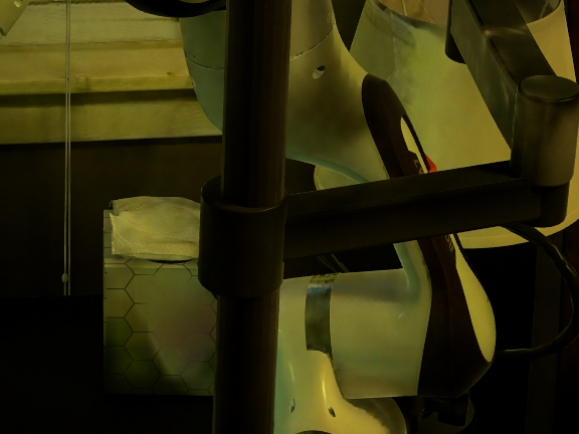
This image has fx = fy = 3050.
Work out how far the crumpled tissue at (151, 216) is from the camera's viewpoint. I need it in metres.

2.65 metres

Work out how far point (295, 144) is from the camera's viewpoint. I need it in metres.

2.18 metres

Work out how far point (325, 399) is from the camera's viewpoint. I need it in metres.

2.25 metres

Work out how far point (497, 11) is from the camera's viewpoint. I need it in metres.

2.01 metres

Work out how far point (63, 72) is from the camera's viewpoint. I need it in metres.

2.81 metres

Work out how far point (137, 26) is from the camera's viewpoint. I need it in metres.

2.87 metres

